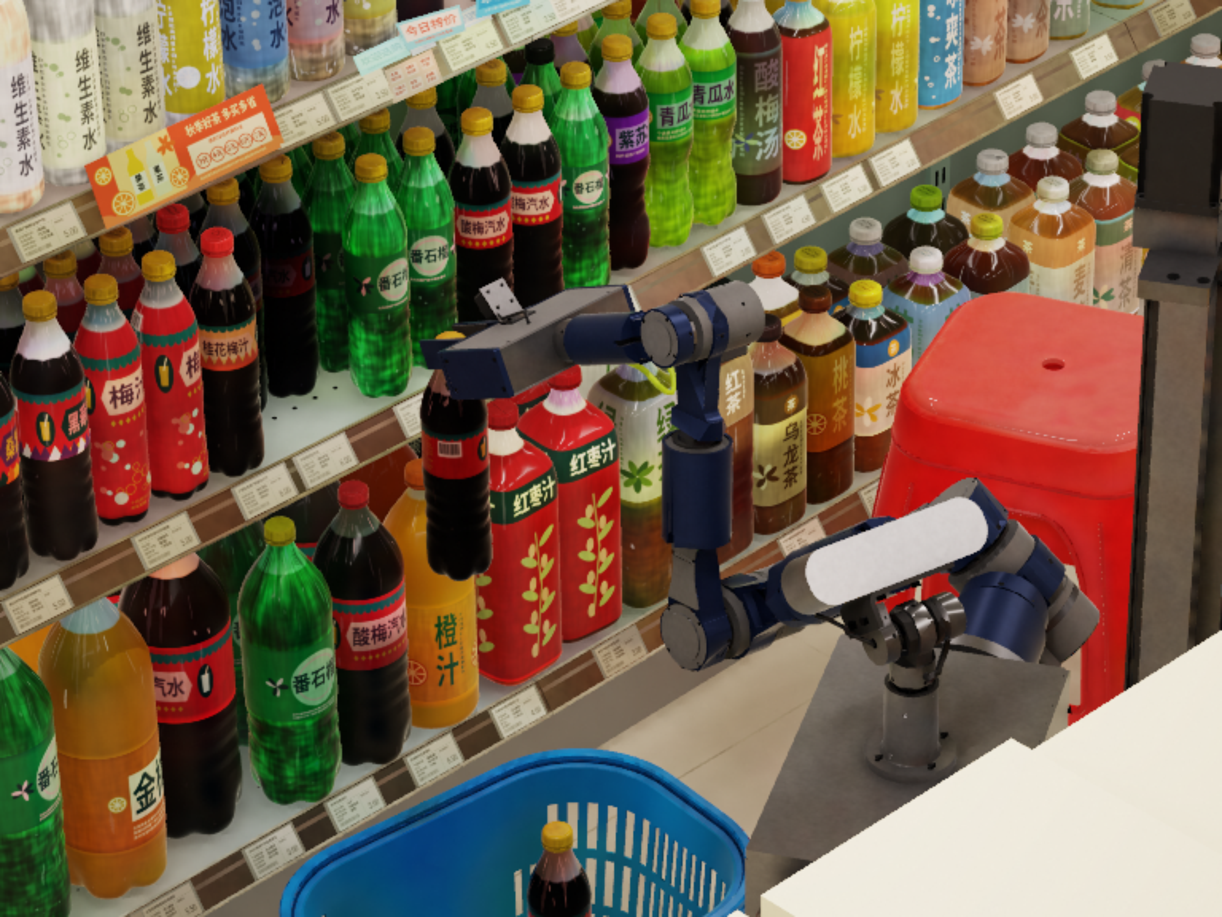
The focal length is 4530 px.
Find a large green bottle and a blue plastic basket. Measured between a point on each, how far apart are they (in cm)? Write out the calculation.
Large green bottle: pixel (298, 706), depth ≈ 429.9 cm
Blue plastic basket: pixel (435, 877), depth ≈ 422.3 cm
Offset in the image plane ≈ 20.5 cm
Depth offset = 429.9 - 422.3 = 7.6 cm
Total distance = √(offset in the image plane² + depth offset²) = √(20.5² + 7.6²) = 21.9 cm
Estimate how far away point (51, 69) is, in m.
3.792
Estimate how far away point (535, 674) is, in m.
4.542
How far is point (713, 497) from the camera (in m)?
3.787
